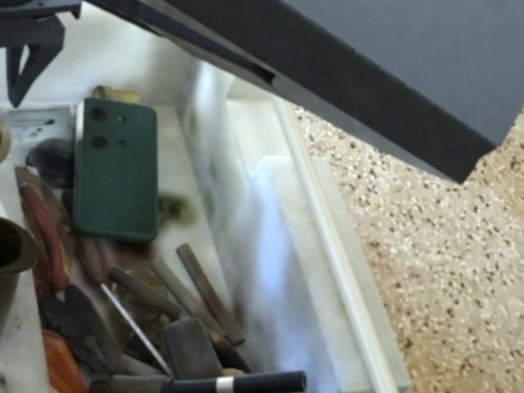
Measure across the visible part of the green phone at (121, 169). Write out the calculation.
Real size ≈ 8.4 cm
Opposite edges: (75, 169), (158, 169)
Apparent size = 158 - 75 = 83 px
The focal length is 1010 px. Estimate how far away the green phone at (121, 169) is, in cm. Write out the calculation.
Depth = focal length · real size / apparent size = 1010 · 8.4 / 83 = 102.2 cm
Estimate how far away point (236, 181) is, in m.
0.978
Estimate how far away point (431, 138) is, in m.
0.439
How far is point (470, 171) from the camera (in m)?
0.459
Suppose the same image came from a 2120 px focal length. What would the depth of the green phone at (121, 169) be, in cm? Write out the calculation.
Depth = focal length · real size / apparent size = 2120 · 8.4 / 83 = 214.6 cm
